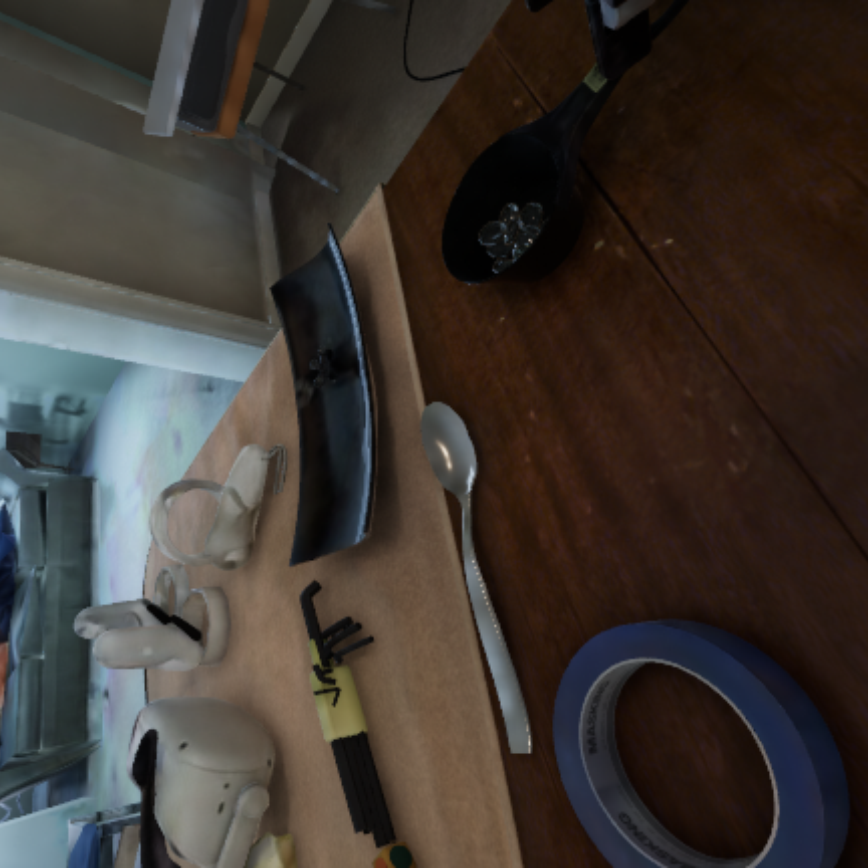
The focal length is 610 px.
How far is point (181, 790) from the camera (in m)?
0.485
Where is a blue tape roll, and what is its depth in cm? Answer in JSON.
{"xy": [738, 672], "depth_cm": 22.7}
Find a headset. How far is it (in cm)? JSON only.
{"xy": [228, 768], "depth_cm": 48.6}
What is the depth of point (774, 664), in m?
0.237
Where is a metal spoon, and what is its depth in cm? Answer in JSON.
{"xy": [449, 428], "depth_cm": 39.5}
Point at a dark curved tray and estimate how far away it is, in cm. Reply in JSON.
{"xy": [328, 483], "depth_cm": 48.0}
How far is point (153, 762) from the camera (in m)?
0.521
